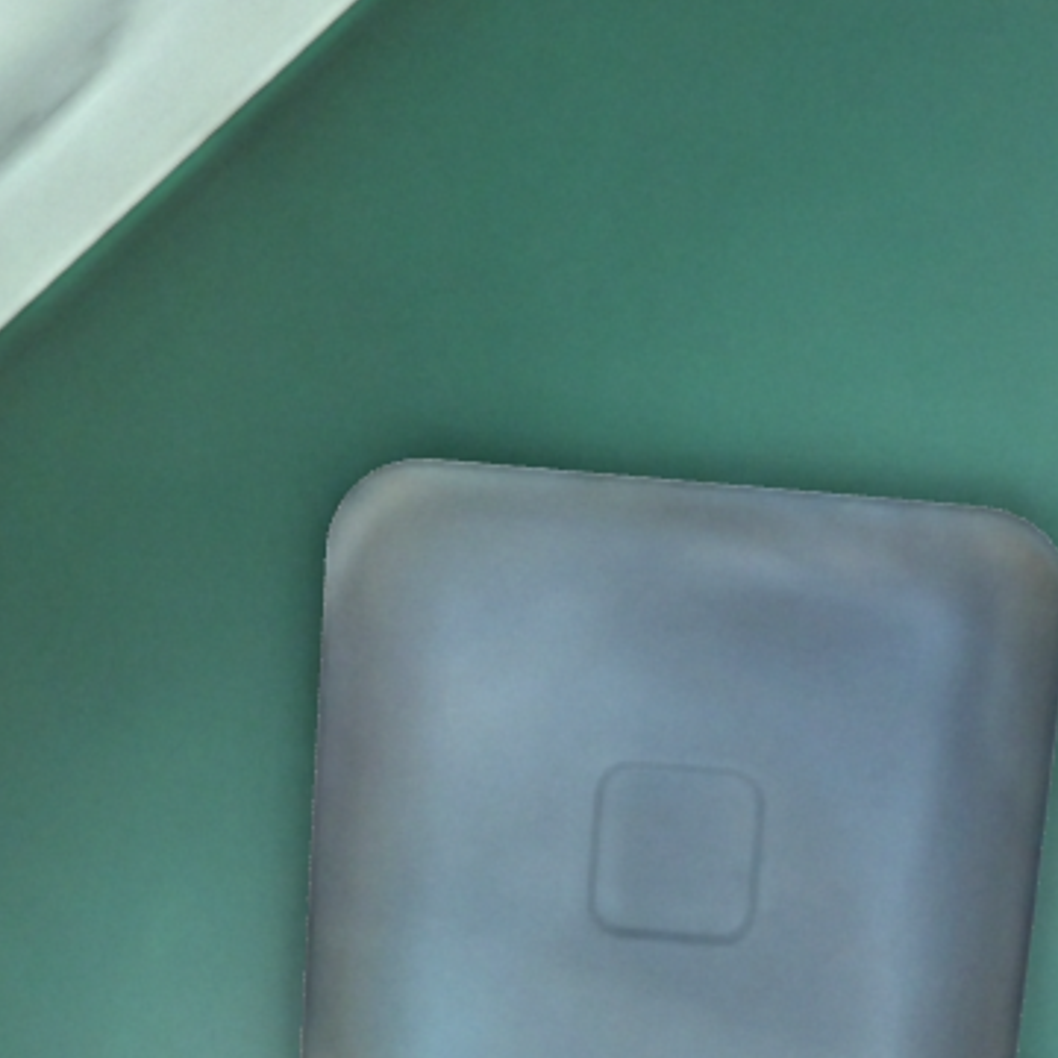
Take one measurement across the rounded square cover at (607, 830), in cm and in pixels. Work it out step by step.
True size: about 7.4 cm
Edge pixels: (311, 805), (1039, 868)
Size in pixels = sqrt((1039 - 311)^2 + (868 - 805)^2) = 731 px
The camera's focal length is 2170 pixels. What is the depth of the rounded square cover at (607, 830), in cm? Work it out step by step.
Depth = focal length * true size / size in pixels = 2170 * 7.4 / 731 = 22.0 cm
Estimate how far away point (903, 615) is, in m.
0.21
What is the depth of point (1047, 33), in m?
0.21
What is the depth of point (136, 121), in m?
0.21
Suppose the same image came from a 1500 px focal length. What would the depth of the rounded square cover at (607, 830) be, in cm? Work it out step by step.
Depth = focal length * true size / size in pixels = 1500 * 7.4 / 731 = 15.2 cm
